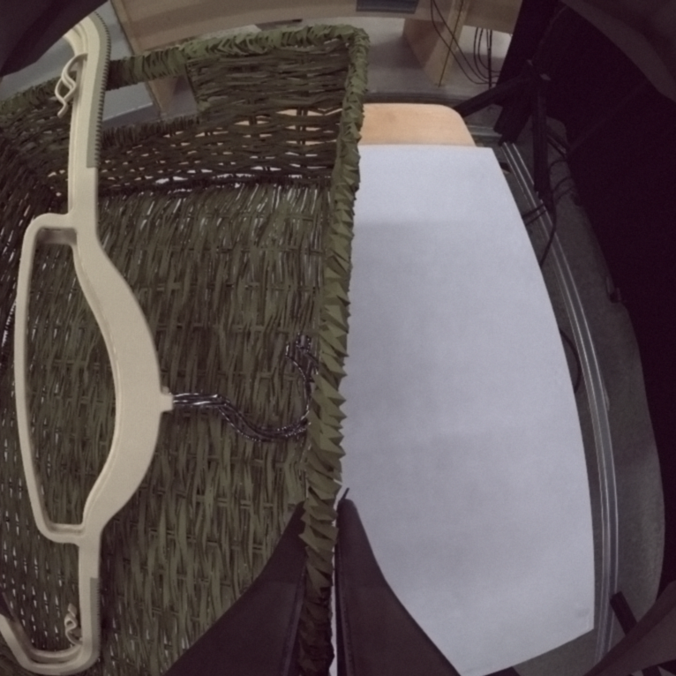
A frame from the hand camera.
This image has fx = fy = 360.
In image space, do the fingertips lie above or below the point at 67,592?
Above.

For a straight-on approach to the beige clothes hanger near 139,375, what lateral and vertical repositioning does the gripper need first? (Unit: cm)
Left 8.3 cm and up 1.4 cm.

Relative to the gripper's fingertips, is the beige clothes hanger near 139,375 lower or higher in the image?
Higher.

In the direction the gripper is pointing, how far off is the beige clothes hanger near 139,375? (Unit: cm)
5.0 cm.

